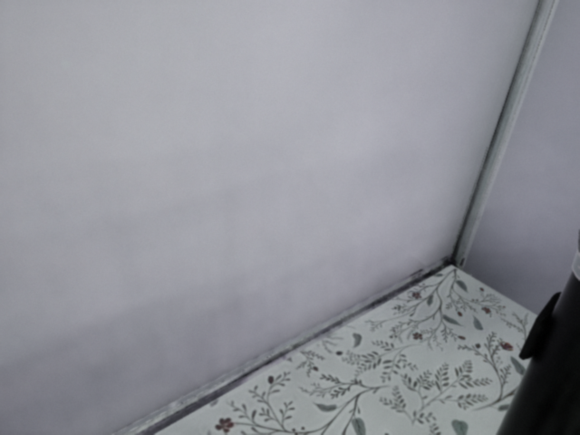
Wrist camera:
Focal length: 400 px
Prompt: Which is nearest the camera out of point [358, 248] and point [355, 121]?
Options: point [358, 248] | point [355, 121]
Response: point [355, 121]

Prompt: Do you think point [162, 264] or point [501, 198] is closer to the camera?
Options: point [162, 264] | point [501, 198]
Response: point [162, 264]

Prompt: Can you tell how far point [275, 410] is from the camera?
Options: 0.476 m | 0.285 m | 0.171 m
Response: 0.476 m

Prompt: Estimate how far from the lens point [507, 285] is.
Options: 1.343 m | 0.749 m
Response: 0.749 m

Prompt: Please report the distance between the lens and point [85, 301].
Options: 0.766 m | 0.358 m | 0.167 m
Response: 0.358 m

